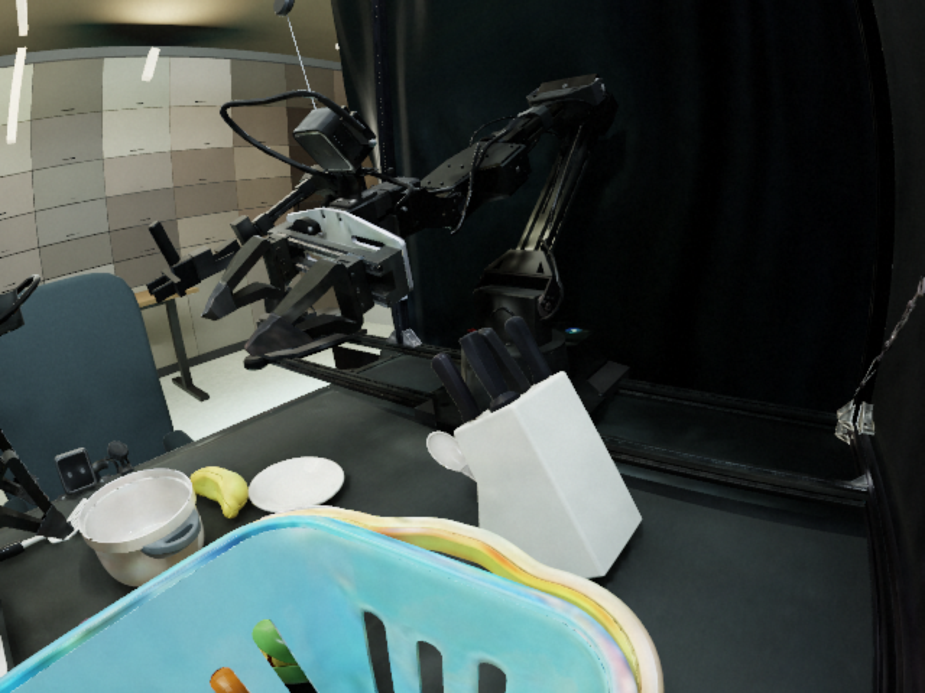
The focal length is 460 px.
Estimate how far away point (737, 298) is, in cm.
48.4
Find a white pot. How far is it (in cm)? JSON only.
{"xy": [162, 511], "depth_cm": 36.8}
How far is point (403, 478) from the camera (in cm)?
45.1
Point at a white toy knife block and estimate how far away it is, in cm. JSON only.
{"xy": [518, 468], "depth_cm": 29.6}
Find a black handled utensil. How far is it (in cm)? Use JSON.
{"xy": [477, 348], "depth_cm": 30.0}
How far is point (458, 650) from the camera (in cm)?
16.3
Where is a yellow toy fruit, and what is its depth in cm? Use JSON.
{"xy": [236, 494], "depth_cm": 38.2}
